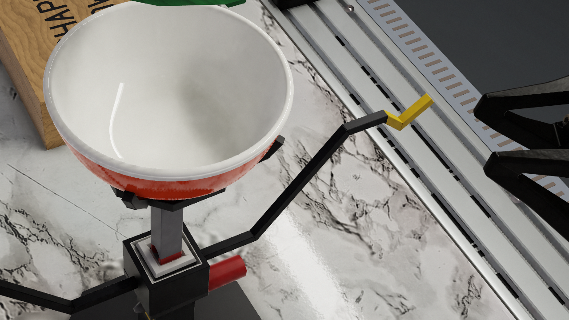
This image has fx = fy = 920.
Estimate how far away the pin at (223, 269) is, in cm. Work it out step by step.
Physical size ≈ 1.6 cm
Edges: (219, 260), (229, 283)
Apparent size = √((229 - 219)² + (283 - 260)²) = 25 px
Distance from the camera = focal length · physical size / apparent size = 920 · 1.6 / 25 = 58.9 cm
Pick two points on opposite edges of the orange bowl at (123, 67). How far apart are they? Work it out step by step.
Physical size ≈ 11.5 cm
Edges: (43, 95), (291, 107)
Apparent size = √((291 - 43)² + (107 - 95)²) = 248 px
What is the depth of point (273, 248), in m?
0.735
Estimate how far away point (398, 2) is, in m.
0.962
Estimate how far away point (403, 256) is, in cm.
74.2
